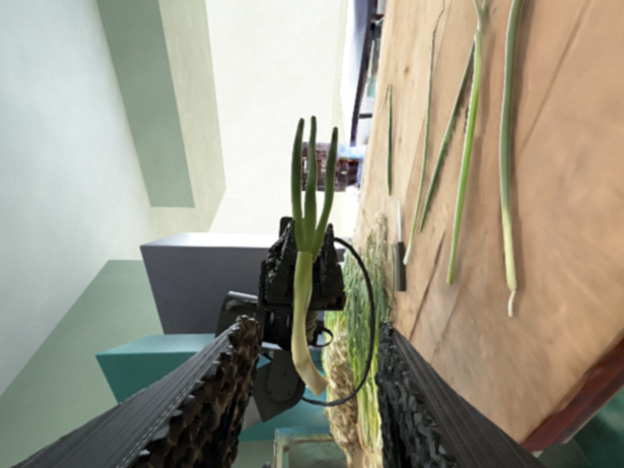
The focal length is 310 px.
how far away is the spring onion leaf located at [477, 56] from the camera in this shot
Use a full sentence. The spring onion leaf located at [477, 56] appears at a camera distance of 32.2 cm.
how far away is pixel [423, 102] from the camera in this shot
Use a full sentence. Pixel [423, 102] appears at a camera distance of 49.4 cm.
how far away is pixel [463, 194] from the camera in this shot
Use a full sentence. Pixel [463, 194] appears at a camera distance of 34.9 cm.
